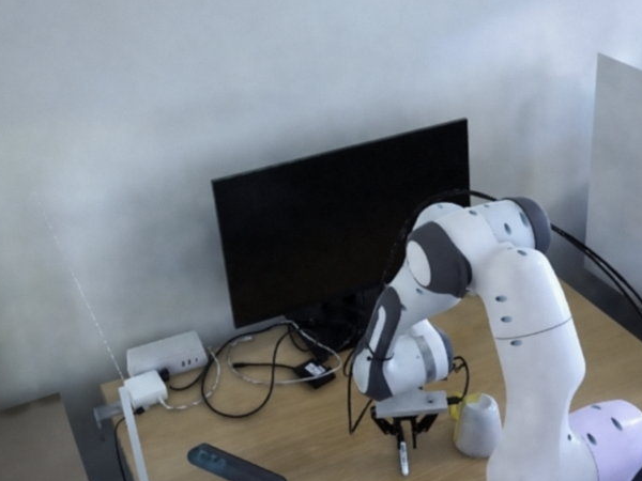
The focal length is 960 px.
What's the depth to the white power adapter seen at (x=147, y=385)?
about 2.18m

What is the direct line distance between the small black adapter box seen at (x=309, y=370) and the spot at pixel (x=288, y=339)?
about 0.16m

Quick one: the spot at pixel (x=536, y=414) or the spot at pixel (x=457, y=377), which is farther out from the camera?
the spot at pixel (x=457, y=377)

What depth would a depth sensor at the camera report for the small black adapter box seen at (x=309, y=370)?
about 2.21m

Is the spot at pixel (x=288, y=339) more remote from the camera than the spot at pixel (x=142, y=67)?
yep

Work out how far the spot at pixel (x=42, y=195) is from the camera's viewpoint.
about 2.06m

